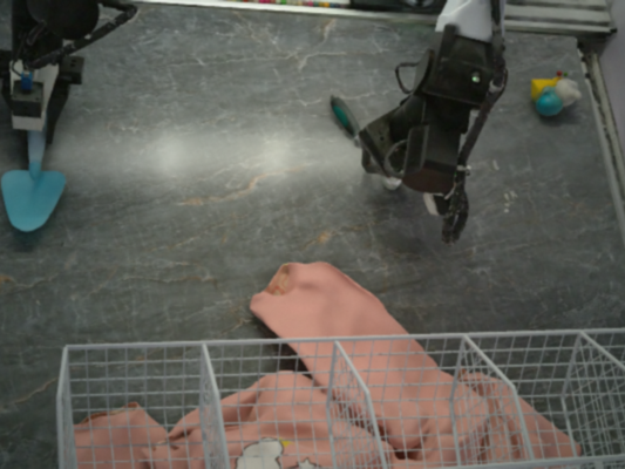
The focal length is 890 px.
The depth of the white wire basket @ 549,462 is 57.8 cm.
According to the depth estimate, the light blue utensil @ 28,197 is 105.3 cm from the camera.
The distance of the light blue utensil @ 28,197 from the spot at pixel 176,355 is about 25.6 cm.
